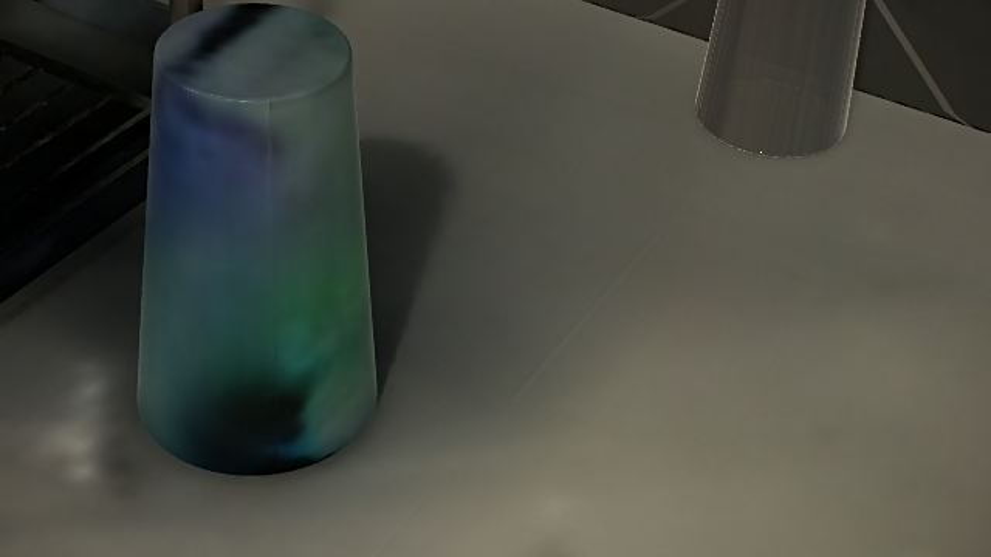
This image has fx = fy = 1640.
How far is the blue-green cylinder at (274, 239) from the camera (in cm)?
51.0
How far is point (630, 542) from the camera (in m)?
0.524
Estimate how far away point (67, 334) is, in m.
0.586
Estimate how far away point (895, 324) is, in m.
0.623
